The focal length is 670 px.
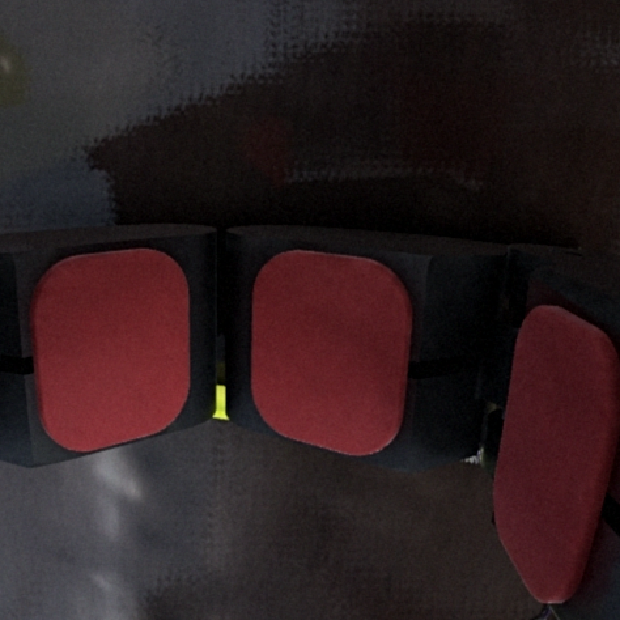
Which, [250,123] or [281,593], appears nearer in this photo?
[250,123]

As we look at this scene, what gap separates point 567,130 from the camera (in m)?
0.127

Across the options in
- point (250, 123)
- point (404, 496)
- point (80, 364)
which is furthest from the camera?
point (404, 496)

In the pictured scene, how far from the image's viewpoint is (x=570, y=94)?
12.4 cm

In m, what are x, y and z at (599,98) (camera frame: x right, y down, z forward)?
(0.058, -0.044, 0.123)

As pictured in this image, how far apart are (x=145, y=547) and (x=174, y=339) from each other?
0.341ft

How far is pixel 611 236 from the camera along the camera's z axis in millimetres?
132

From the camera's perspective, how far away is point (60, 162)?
0.150 m

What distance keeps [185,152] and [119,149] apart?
0.053ft

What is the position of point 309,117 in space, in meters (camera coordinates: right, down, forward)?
(0.000, -0.040, 0.136)

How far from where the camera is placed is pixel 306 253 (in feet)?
0.371

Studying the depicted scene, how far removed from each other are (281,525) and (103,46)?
0.132 metres

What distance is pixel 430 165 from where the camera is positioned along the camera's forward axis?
0.444 feet

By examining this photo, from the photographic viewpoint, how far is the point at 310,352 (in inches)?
4.54

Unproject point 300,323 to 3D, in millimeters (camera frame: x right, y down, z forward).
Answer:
(-2, 2, 115)

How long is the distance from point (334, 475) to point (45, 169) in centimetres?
10.6

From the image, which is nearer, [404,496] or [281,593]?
[404,496]

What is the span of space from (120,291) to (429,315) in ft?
0.168

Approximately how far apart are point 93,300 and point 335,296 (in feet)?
0.131

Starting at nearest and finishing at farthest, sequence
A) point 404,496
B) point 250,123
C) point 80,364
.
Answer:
point 80,364 < point 250,123 < point 404,496

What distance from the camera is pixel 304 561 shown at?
0.182m

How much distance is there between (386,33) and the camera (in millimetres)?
127
